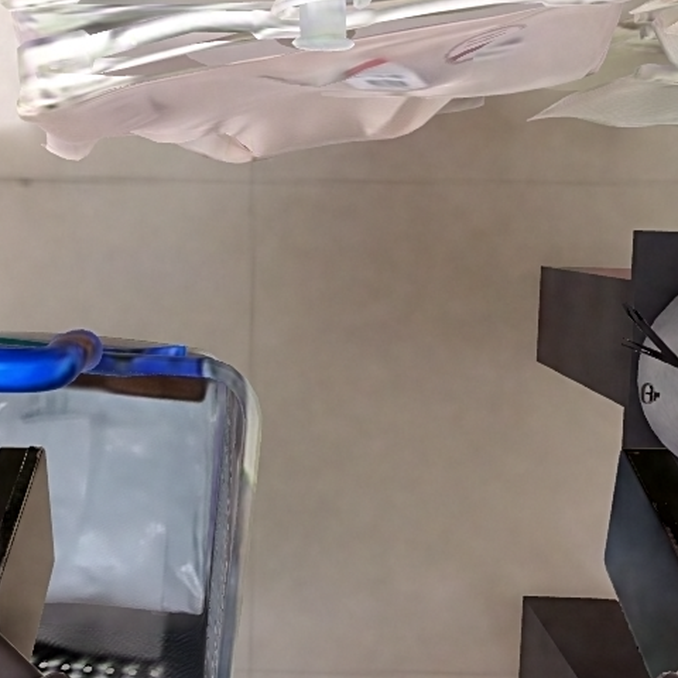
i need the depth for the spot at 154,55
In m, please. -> Close to 0.566 m.
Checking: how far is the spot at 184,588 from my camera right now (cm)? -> The depth is 139.7 cm.
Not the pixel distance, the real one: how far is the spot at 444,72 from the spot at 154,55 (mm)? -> Somewhere around 183 mm.
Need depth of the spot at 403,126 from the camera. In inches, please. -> 32.4 in from the camera.
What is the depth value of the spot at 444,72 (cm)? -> Roughly 68.1 cm from the viewpoint.
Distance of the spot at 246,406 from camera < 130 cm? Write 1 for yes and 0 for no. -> 1
